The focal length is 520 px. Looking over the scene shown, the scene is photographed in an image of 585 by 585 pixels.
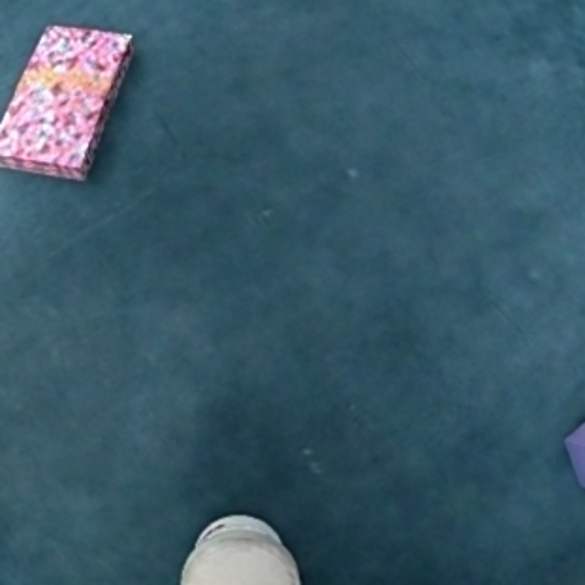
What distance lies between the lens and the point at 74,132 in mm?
262

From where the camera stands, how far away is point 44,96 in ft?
0.86

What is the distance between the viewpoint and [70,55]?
0.881 ft

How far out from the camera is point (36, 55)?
266mm

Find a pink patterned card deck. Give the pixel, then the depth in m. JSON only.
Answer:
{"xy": [78, 63], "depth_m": 0.268}

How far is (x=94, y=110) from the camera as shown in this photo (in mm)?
265

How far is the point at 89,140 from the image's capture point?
263 millimetres
